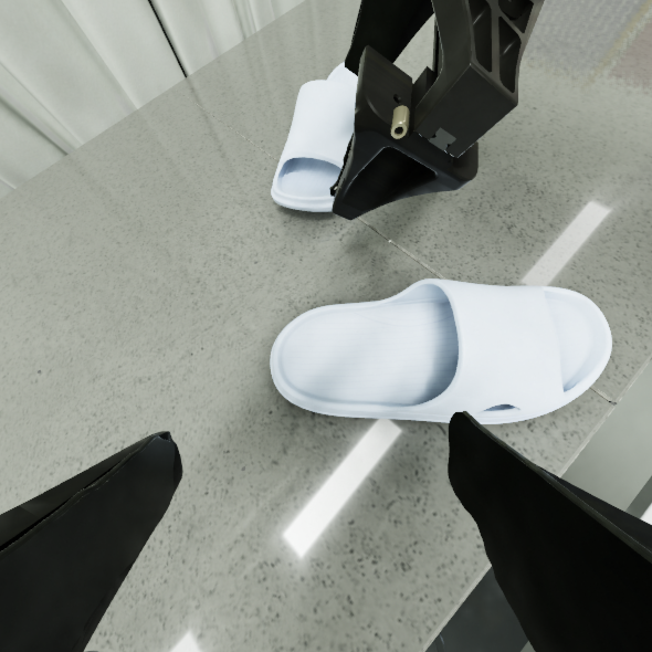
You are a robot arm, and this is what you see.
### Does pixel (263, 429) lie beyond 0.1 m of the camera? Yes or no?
yes

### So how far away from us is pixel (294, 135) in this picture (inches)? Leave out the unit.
9.0

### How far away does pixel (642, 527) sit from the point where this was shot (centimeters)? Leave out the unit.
4.2

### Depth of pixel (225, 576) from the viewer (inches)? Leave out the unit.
6.1

